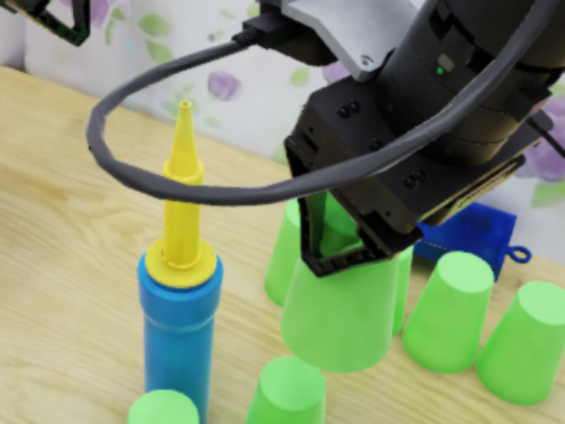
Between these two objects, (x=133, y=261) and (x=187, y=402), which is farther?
(x=133, y=261)

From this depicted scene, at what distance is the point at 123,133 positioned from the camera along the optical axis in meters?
0.841

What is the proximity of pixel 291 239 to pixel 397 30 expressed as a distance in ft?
1.043

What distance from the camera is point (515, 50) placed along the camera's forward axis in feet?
0.712

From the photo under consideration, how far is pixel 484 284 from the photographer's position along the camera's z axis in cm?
61.4

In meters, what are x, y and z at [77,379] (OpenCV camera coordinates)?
(-0.154, 0.125, 0.613)

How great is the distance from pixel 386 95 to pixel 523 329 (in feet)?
1.107

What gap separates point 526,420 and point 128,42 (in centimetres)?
51.0

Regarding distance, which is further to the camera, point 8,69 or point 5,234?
point 8,69

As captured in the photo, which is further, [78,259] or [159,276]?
[78,259]

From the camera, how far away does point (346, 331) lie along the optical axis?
41.2 centimetres

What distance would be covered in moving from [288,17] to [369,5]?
3.6 centimetres

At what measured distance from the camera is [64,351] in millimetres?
631

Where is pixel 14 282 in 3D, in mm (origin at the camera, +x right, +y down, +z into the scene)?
(-222, 59, 677)

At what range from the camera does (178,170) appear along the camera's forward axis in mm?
437

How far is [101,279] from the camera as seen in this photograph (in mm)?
689

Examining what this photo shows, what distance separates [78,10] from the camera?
543 mm
